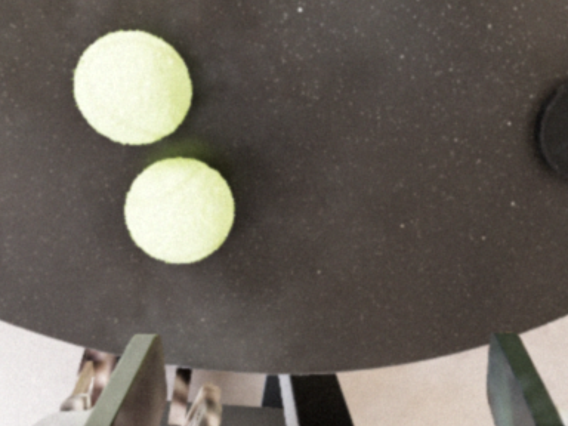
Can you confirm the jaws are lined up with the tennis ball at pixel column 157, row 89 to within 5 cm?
no
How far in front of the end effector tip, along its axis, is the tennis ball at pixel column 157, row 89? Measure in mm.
190 mm
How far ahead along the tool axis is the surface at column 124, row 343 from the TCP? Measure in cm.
22.2 cm
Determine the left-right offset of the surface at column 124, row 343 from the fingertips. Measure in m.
left 0.150 m
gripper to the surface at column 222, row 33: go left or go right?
left
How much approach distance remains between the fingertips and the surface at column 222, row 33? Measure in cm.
26.2 cm
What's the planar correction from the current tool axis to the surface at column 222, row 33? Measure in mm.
left 72 mm and up 66 mm
